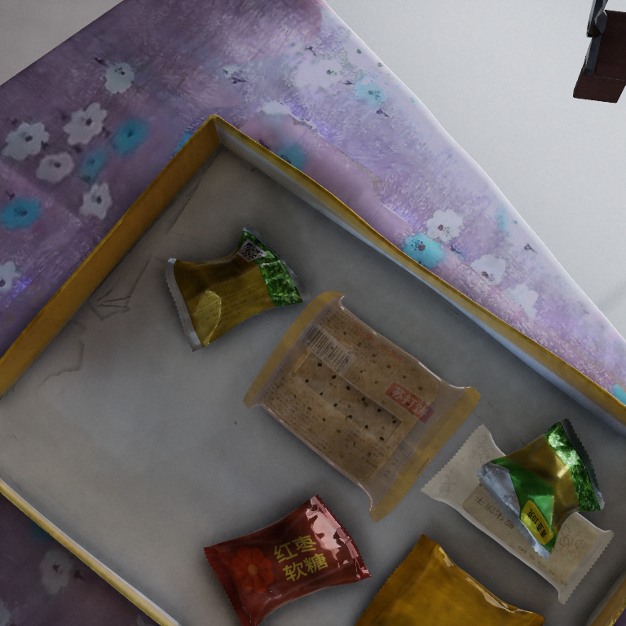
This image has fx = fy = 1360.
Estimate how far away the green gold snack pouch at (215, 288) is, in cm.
72.6
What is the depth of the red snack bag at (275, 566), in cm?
69.5
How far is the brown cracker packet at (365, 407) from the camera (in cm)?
71.5
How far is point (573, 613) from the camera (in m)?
0.688
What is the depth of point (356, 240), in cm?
74.3
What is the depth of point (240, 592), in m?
0.681
